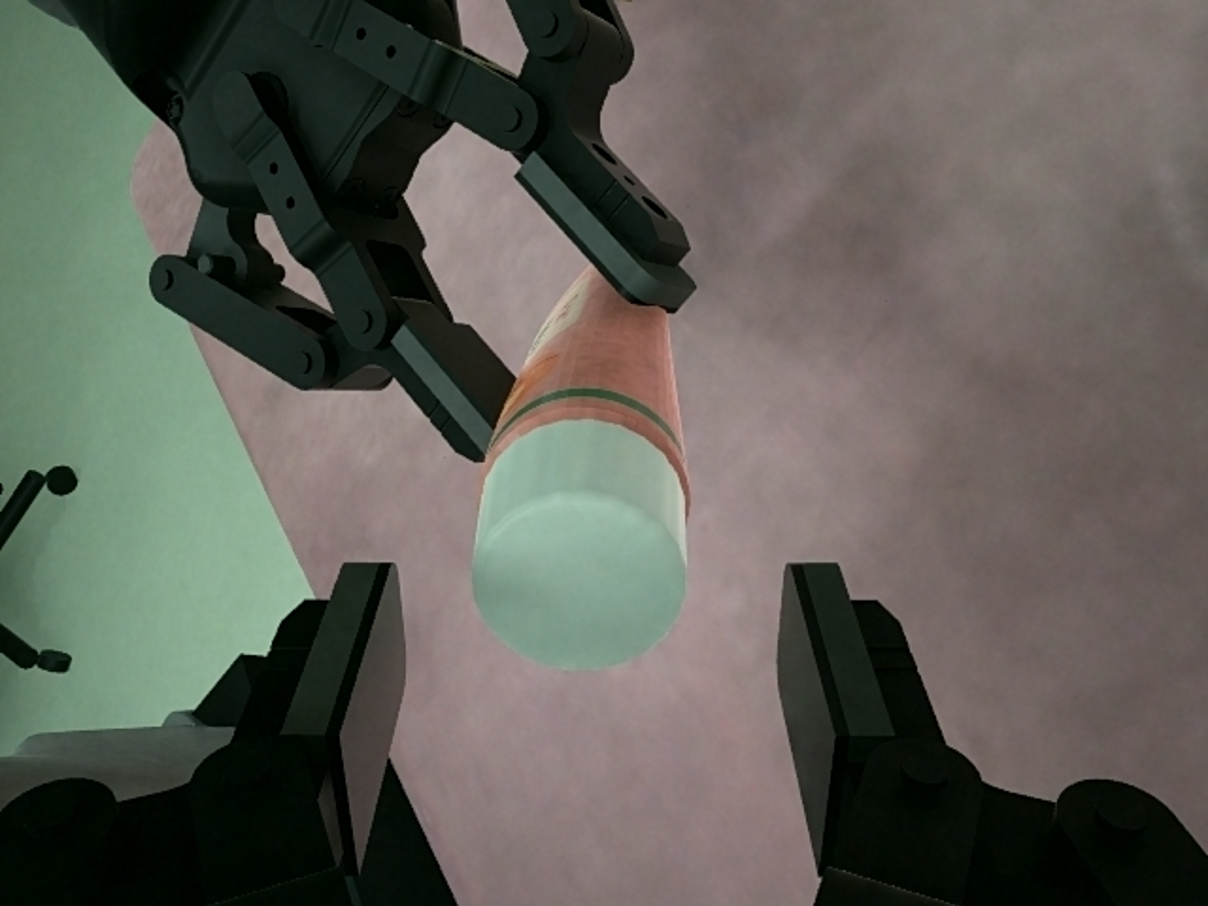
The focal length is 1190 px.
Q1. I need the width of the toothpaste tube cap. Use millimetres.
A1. 30 millimeters

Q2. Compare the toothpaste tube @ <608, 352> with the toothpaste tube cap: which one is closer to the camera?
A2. the toothpaste tube cap

